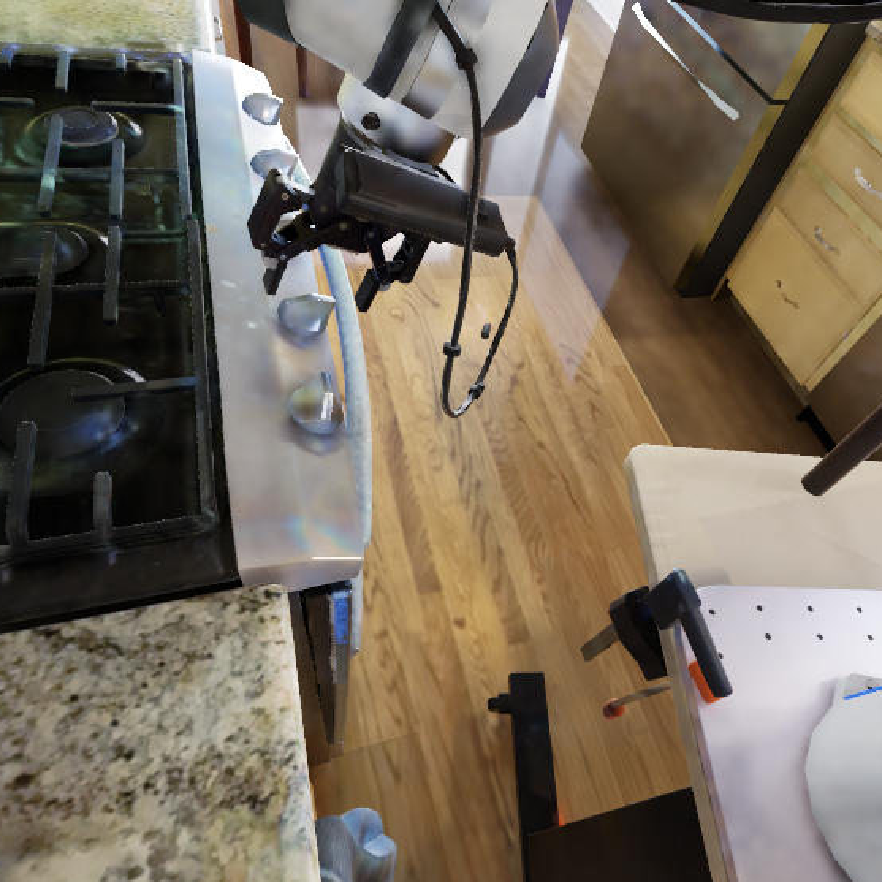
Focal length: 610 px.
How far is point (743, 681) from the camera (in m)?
0.494
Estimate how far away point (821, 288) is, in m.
1.780
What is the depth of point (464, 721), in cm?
126.8
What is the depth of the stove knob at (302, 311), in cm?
54.8
